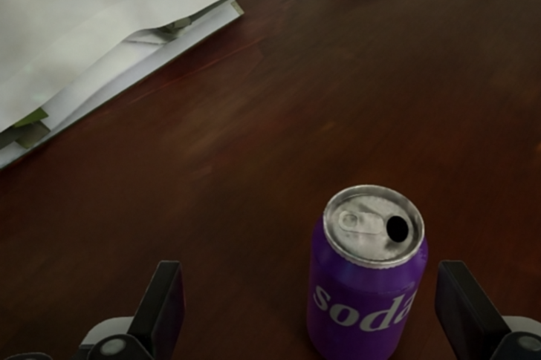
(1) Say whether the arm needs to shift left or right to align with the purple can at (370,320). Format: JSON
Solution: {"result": "right"}
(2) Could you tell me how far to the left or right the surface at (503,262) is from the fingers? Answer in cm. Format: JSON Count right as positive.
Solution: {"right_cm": 17.1}
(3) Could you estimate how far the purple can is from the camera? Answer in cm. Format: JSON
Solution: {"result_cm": 25.5}
